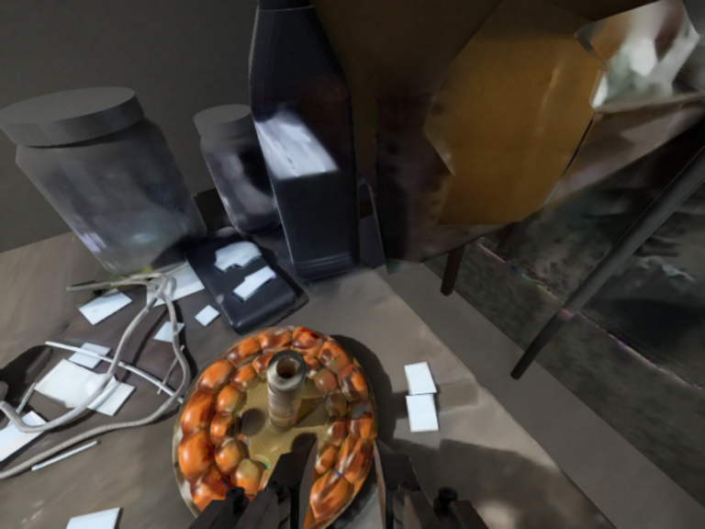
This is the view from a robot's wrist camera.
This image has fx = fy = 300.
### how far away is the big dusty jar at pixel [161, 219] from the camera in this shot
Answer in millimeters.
306 millimeters from the camera.

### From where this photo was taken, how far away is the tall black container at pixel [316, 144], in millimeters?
227 millimeters.

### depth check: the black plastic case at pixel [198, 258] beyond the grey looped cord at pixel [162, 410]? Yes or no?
Yes

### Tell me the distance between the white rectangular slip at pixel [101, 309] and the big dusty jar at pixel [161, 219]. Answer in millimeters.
About 114 millimeters, straight-line.

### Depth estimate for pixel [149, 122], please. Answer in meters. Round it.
0.29 meters or so.

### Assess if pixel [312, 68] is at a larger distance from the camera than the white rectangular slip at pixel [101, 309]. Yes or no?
No

